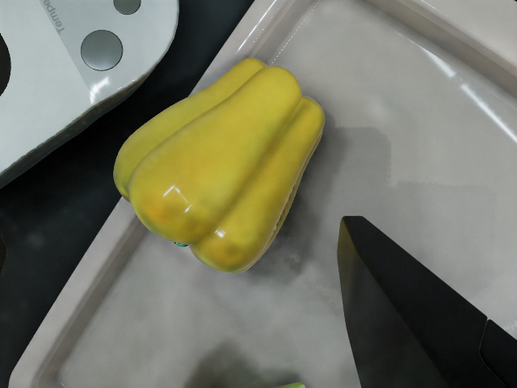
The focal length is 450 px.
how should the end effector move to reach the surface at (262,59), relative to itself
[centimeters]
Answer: Right: 1.9 cm / up: 1.5 cm / forward: 7.6 cm
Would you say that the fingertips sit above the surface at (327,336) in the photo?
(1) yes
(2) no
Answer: 1
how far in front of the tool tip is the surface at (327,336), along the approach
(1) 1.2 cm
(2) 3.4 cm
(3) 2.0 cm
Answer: 2
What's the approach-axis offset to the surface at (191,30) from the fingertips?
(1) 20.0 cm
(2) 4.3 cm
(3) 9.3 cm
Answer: 3
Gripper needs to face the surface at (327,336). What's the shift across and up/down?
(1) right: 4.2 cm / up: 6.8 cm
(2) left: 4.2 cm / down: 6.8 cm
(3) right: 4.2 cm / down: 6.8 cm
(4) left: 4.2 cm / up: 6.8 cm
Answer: 3
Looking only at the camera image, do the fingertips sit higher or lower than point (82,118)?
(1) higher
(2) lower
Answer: 2
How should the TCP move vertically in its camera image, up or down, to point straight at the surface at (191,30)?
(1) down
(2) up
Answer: 2
